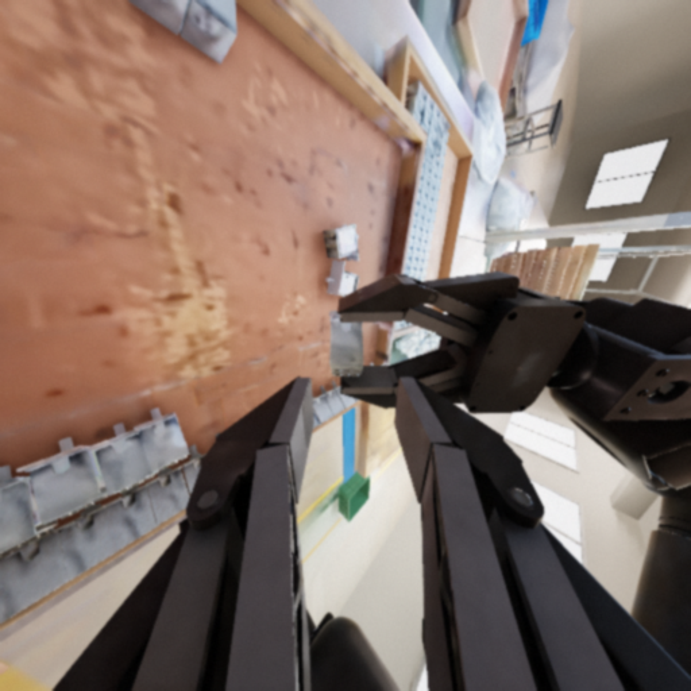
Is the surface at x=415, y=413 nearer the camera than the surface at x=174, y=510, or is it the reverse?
the surface at x=415, y=413
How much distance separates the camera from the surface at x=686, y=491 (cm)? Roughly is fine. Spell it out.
twenty-seven centimetres
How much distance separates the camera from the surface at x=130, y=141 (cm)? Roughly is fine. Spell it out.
thirteen centimetres
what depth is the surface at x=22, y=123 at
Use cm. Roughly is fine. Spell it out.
ten centimetres
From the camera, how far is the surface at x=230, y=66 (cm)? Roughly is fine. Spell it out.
fifteen centimetres
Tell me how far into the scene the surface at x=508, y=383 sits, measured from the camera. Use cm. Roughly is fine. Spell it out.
thirteen centimetres
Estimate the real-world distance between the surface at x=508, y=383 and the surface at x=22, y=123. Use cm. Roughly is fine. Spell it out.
thirty centimetres
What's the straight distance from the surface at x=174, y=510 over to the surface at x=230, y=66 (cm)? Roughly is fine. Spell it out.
thirty-four centimetres
